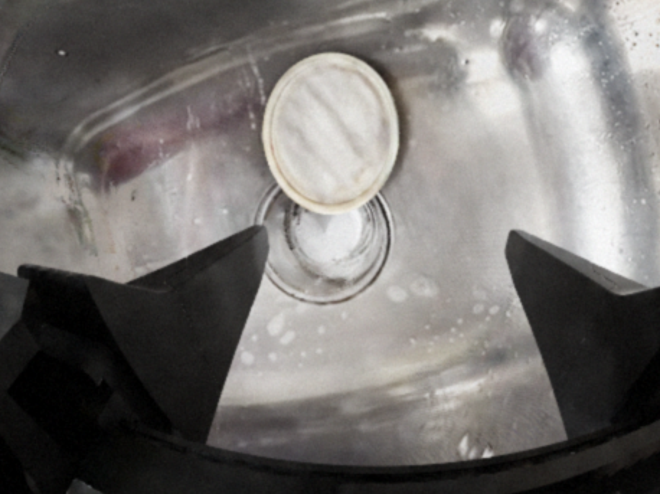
end effector line-up move for the round cream-white disc at (345, 164): left 2.3 centimeters, then up 0.1 centimeters
the point at (415, 9) L/R of the fingertips: right
fingertip offset to the point at (533, 79): right 11.1 centimeters, then up 6.2 centimeters, then forward 12.6 centimeters
jaw tips to the round cream-white disc at (345, 164) forward along the approach axis: 9.4 centimeters
the point at (415, 9) ahead of fingertips along the tool axis: 12.4 centimeters
